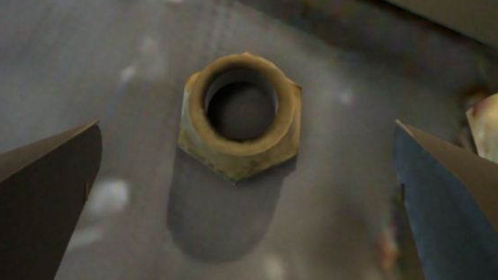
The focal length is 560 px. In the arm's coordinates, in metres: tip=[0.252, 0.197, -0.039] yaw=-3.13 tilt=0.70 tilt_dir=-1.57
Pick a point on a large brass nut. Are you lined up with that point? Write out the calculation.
Large brass nut: pixel (242, 156)
Spot straight below the gripper: (247, 160)
Offset right in the picture ≈ -0.001 m
Offset up in the picture ≈ 0.000 m
Picture right, in the arm's axes = (cos(yaw), sin(yaw)) = (cos(-3.13), sin(-3.13)) = (-1.000, -0.012)
Picture up, in the arm's axes = (-sin(yaw), cos(yaw)) = (0.012, -1.000)
Move = offset right · picture right + offset up · picture up = -0.001 · (-1.000, -0.012) + 0.000 · (0.012, -1.000) = (0.001, 0.000) m
Target = tip + move = (0.252, 0.197) + (0.001, 0.000) = (0.253, 0.197) m
Distance to move = √(0.001² + 0.000²) = 0.001 m
Lined up (within 0.02 m)? 0.001 < 0.02, so yes
